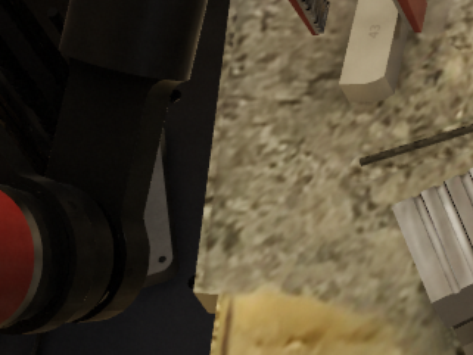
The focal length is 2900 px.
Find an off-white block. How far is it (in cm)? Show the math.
Position in the image: (369, 61)
Opposite edges: (349, 37), (403, 49)
Size in pixels = √((403 − 349)² + (49 − 37)²) = 55 px
Real size ≈ 2.9 cm
Depth = focal length × real size / size in pixels = 2900 × 2.9 / 55 = 152.9 cm
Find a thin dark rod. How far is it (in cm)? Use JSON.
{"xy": [457, 131], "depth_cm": 150.8}
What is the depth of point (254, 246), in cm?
150.9
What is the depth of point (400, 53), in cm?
154.7
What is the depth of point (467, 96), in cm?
152.4
